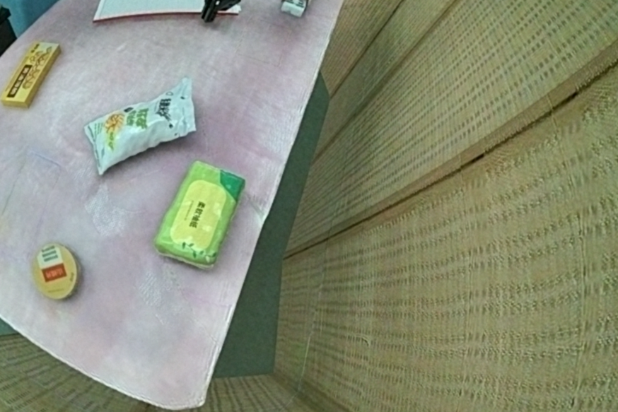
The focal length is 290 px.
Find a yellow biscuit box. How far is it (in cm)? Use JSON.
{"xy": [25, 73], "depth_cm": 38.1}
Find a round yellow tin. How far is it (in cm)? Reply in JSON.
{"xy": [61, 270], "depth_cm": 31.1}
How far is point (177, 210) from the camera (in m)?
0.359
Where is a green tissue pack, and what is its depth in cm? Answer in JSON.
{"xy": [206, 187], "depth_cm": 38.2}
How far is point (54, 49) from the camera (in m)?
0.418
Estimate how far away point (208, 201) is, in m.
0.375
